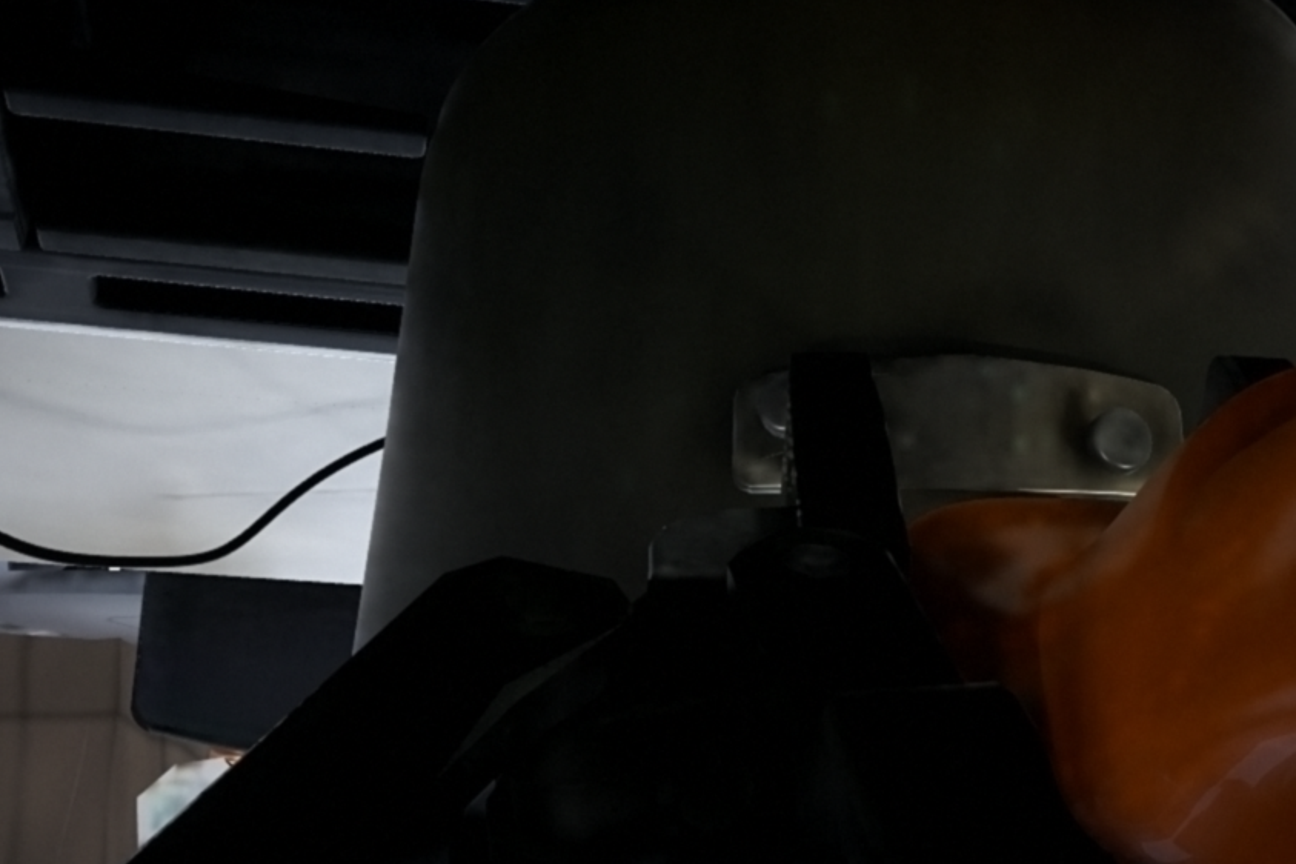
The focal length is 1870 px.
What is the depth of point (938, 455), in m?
0.211
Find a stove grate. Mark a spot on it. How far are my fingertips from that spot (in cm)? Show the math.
Where the fingertips would meet: pixel (1024, 456), depth ≈ 17.2 cm
Stove grate: pixel (51, 23), depth ≈ 38.6 cm
Ahead = object depth − fingertip depth = 38.6 − 17.2 = 21.4 cm
Right of the fingertips ≈ -15.7 cm
Down from the fingertips ≈ -9.0 cm
Straight-line distance = √(ahead² + right² + down²) = √(21.4² + (-15.7)² + (-9.0)²) = 28.0 cm
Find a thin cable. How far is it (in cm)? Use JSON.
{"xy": [3, 540], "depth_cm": 49.4}
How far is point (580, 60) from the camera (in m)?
0.254
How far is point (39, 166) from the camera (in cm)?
44.7
